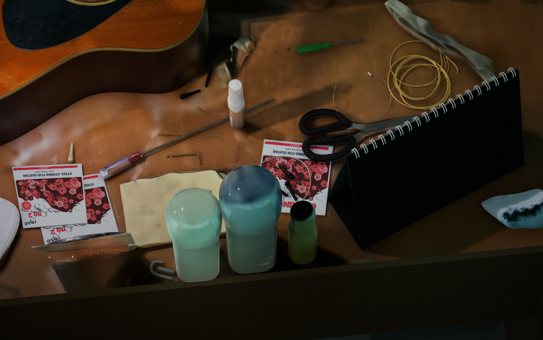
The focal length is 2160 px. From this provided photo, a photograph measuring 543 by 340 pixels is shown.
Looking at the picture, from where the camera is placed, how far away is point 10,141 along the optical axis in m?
2.886

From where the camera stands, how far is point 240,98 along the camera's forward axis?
2.824 m

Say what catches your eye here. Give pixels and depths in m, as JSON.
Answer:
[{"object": "gray cloth rag", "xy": [423, 32], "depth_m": 2.945}, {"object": "small bottle", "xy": [305, 251], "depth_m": 2.761}, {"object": "black scissors", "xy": [337, 138], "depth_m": 2.872}, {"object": "large translucent bottle", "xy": [256, 220], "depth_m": 2.644}, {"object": "desk calendar", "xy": [459, 161], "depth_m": 2.785}, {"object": "string package", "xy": [110, 236], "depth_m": 2.654}]

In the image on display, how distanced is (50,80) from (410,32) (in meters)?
0.499

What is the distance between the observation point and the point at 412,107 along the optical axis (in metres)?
2.903

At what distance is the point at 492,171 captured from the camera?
2.837m

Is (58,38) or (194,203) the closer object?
(194,203)

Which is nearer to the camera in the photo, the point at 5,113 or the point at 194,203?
the point at 194,203

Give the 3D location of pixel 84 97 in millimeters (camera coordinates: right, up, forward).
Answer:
(-253, 98, 2916)

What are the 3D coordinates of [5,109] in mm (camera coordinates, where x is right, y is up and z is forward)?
(-346, 79, 2815)

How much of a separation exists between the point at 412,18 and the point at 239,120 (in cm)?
28.6

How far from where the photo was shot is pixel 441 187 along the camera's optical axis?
2.803m

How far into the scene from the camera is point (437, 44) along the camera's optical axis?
115.53 inches

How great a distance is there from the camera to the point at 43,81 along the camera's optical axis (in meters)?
2.818

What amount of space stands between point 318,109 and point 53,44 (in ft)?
1.195

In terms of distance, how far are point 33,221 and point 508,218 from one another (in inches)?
24.37

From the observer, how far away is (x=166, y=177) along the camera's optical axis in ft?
9.353
